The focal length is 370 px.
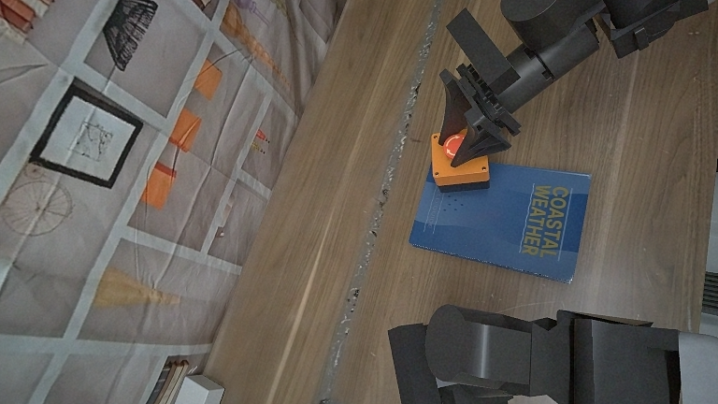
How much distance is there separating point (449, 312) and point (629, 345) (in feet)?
0.38

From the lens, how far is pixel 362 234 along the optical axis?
2.242ft

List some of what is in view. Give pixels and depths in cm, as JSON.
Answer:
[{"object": "blue book", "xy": [542, 242], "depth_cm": 52.8}]

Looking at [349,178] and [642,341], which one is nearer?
[642,341]

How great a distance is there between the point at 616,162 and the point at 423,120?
324 mm

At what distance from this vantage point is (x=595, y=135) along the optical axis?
572 mm

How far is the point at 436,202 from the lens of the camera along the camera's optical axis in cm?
61.6

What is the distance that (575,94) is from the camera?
1.987 feet

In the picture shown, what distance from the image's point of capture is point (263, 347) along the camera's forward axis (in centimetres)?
69.1

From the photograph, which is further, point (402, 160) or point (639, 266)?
point (402, 160)

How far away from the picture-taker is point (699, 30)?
1.838ft

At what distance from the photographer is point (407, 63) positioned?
775mm

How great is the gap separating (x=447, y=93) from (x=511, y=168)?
20.4 cm

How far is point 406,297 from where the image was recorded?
610mm

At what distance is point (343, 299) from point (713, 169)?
22.70 inches

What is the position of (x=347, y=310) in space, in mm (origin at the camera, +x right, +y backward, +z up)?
(-21, -645, -192)

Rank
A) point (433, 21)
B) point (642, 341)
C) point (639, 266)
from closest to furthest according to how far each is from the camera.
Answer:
point (642, 341) < point (639, 266) < point (433, 21)

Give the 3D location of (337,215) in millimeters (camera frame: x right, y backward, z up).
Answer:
(-43, -720, -27)
